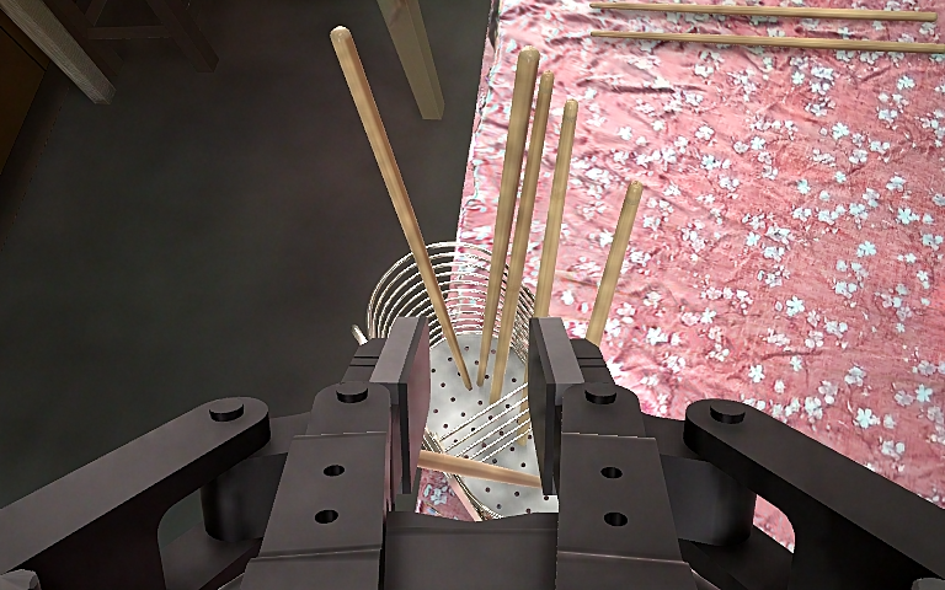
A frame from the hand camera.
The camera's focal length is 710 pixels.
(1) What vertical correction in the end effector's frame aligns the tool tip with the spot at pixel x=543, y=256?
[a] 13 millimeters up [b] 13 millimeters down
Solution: [b] 13 millimeters down
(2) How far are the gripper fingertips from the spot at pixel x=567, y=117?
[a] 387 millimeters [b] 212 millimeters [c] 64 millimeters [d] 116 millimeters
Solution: [d] 116 millimeters
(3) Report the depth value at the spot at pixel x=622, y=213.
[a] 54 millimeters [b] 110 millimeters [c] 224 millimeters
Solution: [c] 224 millimeters
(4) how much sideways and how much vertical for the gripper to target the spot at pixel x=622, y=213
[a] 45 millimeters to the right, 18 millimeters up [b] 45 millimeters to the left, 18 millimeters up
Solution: [a] 45 millimeters to the right, 18 millimeters up
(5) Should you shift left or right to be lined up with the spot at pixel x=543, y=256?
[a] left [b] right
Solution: [b] right
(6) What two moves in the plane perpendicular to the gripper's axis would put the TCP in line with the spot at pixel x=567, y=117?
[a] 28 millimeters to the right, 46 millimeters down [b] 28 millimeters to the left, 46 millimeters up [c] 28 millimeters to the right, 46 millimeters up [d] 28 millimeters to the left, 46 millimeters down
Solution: [c] 28 millimeters to the right, 46 millimeters up
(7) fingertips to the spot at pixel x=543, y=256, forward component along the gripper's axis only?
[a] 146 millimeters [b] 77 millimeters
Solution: [a] 146 millimeters
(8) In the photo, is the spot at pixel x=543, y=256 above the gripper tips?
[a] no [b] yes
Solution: [b] yes
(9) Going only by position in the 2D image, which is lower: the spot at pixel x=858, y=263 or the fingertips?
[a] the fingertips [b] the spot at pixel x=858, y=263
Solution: [a] the fingertips
